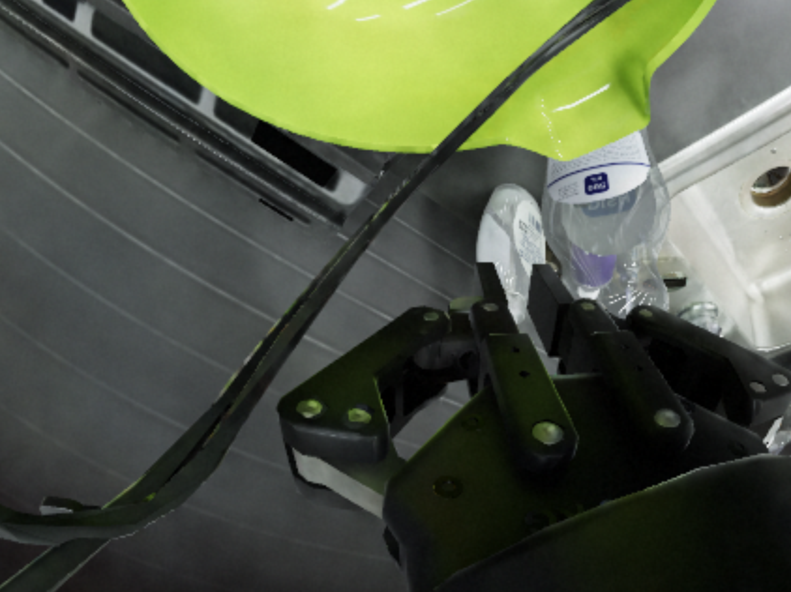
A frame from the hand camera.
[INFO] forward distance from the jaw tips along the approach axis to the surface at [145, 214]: 9.4cm
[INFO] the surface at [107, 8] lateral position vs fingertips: 24.0cm left
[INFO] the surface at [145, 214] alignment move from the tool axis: 23.2cm left / 0.7cm up
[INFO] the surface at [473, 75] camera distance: 15.2cm
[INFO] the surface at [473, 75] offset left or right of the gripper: 1.6cm left
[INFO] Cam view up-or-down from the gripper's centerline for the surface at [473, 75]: Up
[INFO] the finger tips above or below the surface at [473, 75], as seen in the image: Below
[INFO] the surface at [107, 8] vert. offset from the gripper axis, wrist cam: 15.2cm up
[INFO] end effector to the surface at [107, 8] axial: 7.6cm
